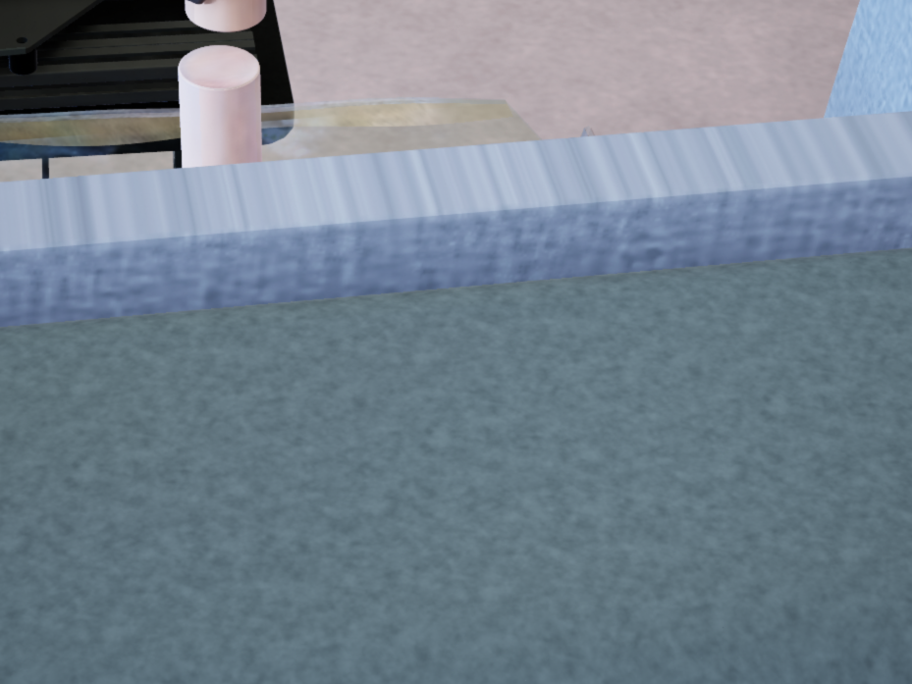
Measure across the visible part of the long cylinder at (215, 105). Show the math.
Actual span ~ 3.0 cm
Endpoints: (179, 107), (261, 104)
Span in the image = sqrt((261 - 179)**2 + (107 - 104)**2) = 82 px
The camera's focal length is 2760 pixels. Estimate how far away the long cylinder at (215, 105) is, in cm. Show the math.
Depth = focal length * actual span / span in the image = 2760 * 3.0 / 82 = 101.0 cm
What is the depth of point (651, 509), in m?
0.61
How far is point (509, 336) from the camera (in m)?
0.66
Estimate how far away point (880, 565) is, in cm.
60.0
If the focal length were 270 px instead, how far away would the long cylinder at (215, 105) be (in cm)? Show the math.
Depth = focal length * actual span / span in the image = 270 * 3.0 / 82 = 9.9 cm
